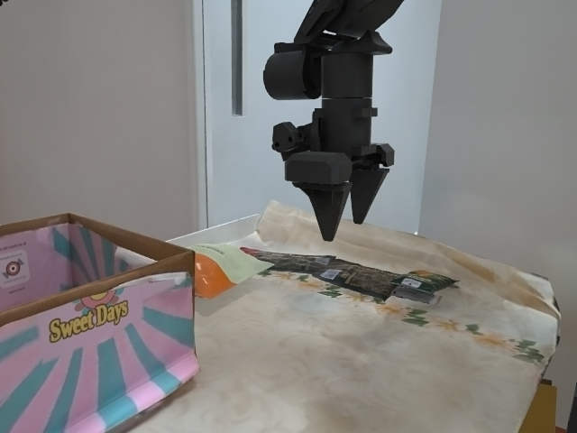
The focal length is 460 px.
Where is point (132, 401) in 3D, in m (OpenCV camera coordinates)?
(-0.105, 0.125, 0.306)

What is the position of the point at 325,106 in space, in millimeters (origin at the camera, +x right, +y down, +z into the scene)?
(41, -121, 505)

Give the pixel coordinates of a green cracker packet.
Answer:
[414, 281]

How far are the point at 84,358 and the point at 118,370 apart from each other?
0.100 ft

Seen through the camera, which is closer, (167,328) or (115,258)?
(167,328)

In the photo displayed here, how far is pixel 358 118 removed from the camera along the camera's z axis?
49.6cm

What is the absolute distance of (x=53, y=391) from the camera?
0.263 meters

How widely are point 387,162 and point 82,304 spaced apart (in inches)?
15.94

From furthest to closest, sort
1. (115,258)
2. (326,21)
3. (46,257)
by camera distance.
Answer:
(326,21)
(46,257)
(115,258)

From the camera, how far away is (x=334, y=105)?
1.626 ft

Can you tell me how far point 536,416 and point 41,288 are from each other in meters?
1.193

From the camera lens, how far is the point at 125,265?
0.374 m

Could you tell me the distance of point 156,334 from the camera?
1.057 ft

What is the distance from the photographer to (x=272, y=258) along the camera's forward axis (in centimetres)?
60.2

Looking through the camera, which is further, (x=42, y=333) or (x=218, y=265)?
(x=218, y=265)

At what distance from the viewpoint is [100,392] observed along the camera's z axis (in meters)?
0.291

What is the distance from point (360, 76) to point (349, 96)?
2.3cm

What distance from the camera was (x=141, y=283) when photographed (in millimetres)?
305
